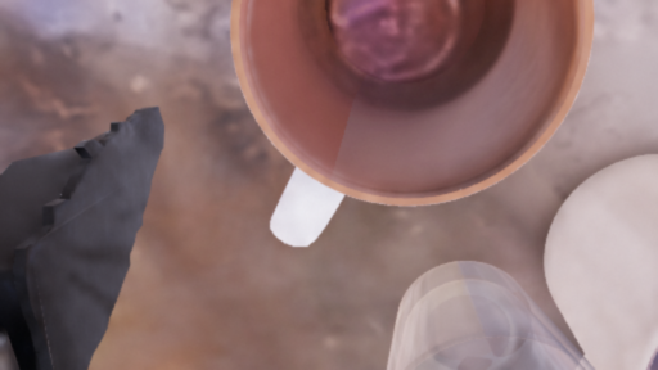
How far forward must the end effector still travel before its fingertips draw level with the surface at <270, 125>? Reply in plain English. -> The surface at <270, 125> is 30 mm ahead.
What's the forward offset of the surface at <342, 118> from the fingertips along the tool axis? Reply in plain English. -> 79 mm or so.
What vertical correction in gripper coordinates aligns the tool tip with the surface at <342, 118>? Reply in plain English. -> Go 41 mm down.
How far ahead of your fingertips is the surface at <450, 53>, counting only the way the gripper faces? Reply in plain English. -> 116 mm along the approach axis.
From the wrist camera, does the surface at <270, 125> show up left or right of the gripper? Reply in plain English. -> I'm going with left.
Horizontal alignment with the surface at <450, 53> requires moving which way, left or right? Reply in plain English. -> Hmm, right.
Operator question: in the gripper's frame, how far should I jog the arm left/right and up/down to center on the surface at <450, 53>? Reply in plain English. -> It's 25 mm right and 32 mm down.
